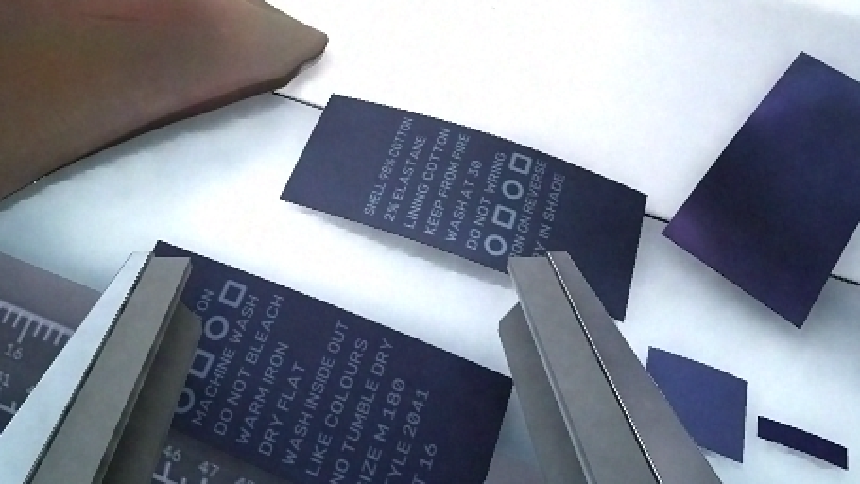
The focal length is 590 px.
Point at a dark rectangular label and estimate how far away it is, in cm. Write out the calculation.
Position in the image: (361, 403)
Edge pixels: (277, 476), (346, 310)
Size in pixels = √((346 − 277)² + (476 − 310)²) = 180 px
Actual size ≈ 4.0 cm
Distance = focal length × actual size / size in pixels = 590 × 4.0 / 180 = 13.1 cm
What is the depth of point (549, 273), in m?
0.113
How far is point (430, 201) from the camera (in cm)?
16.3
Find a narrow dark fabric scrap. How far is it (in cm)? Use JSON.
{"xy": [804, 441], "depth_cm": 13.8}
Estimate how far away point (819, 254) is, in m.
0.160
